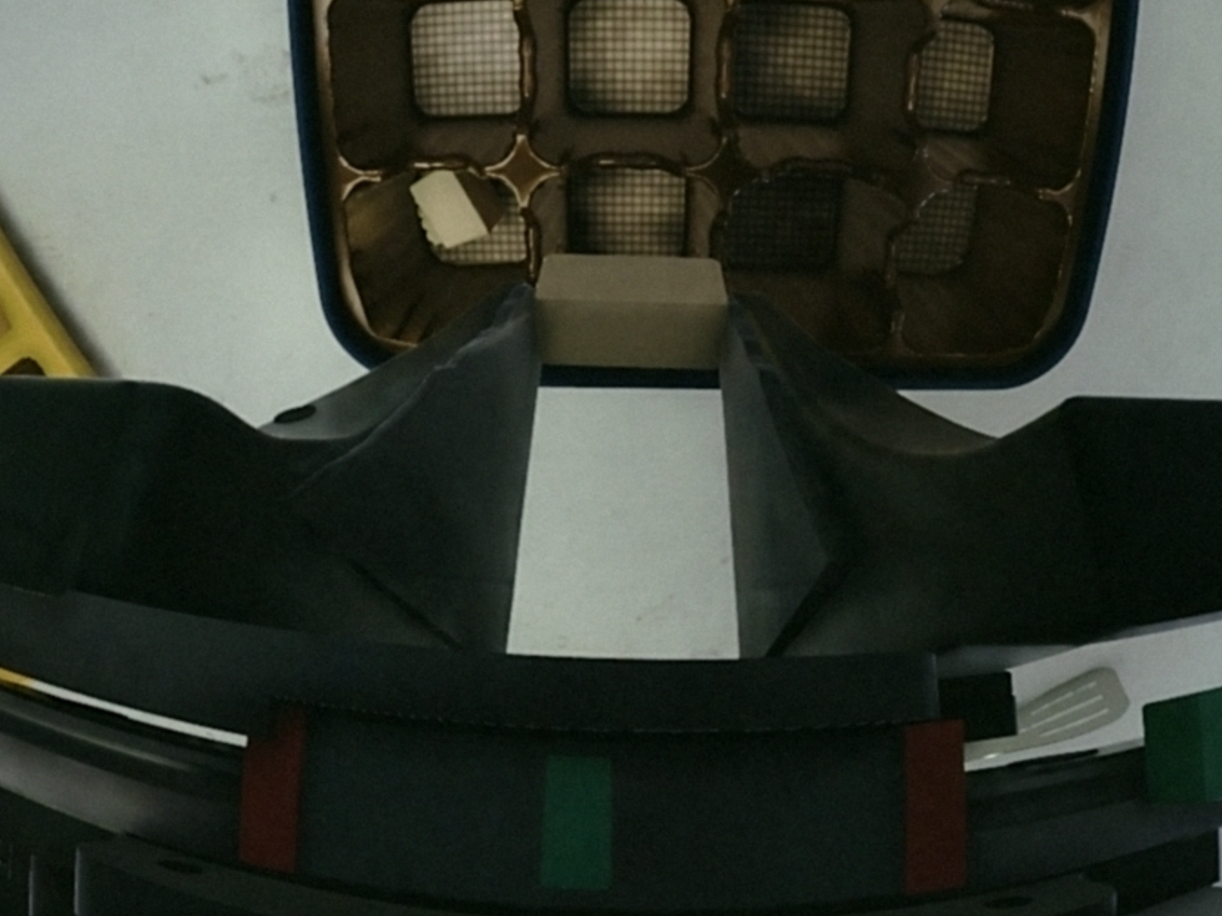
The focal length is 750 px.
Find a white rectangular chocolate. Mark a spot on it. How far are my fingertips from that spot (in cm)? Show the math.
Where the fingertips would meet: at (631, 278), depth ≈ 14.3 cm
White rectangular chocolate: at (584, 294), depth ≈ 14.0 cm
Ahead = object depth − fingertip depth = 14.0 − 14.3 = -0.3 cm
Right of the fingertips ≈ -0.9 cm
Down from the fingertips ≈ 0.3 cm
Total distance = √(ahead² + right² + down²) = √((-0.3)² + (-0.9)² + 0.3²) = 1.0 cm
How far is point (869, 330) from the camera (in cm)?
18.2
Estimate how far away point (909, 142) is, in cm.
15.7
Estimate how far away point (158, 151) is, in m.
0.20
